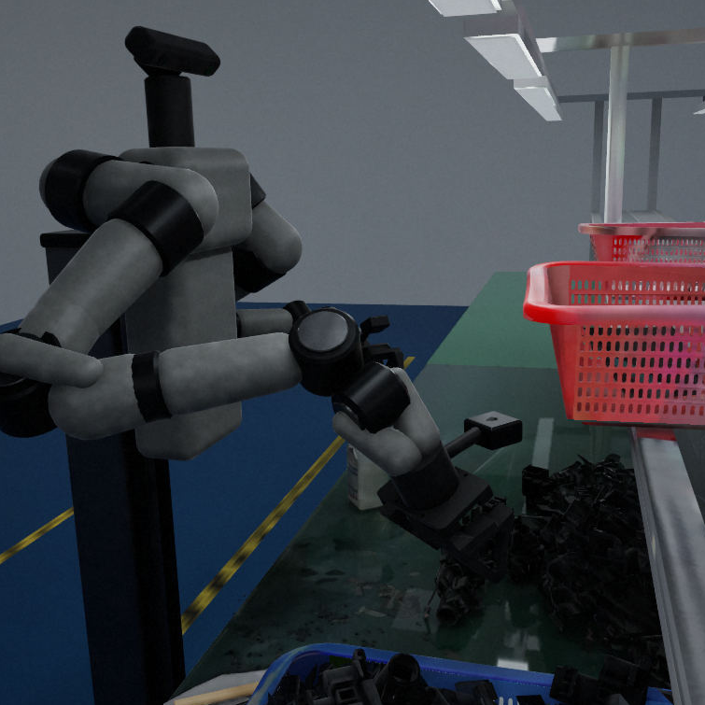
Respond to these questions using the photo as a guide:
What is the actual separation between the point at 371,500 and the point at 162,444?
15.24 inches

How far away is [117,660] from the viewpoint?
1.26 metres

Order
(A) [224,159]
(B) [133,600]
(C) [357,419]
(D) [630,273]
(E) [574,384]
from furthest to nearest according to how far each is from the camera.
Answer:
1. (B) [133,600]
2. (A) [224,159]
3. (D) [630,273]
4. (E) [574,384]
5. (C) [357,419]

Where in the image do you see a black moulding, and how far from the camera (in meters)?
(454, 600), 0.995 meters

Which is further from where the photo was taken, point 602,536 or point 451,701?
point 602,536

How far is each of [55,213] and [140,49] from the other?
221mm

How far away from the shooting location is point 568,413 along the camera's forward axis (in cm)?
78.5

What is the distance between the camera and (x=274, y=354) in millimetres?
729

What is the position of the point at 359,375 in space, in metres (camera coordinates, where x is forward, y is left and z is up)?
(0.735, -0.007, -0.021)

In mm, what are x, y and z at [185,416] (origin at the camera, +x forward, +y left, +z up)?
(1090, 221, -85)

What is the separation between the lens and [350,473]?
1.35 meters

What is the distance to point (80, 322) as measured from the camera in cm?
79.0

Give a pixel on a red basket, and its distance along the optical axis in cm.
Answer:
[636,384], 75.8 cm

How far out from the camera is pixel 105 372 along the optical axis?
723 millimetres

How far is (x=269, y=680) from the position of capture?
71.0cm

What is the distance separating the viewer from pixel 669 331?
73.3 cm

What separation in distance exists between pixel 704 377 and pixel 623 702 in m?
0.45

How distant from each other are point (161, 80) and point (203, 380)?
0.51 meters

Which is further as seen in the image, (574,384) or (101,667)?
(101,667)
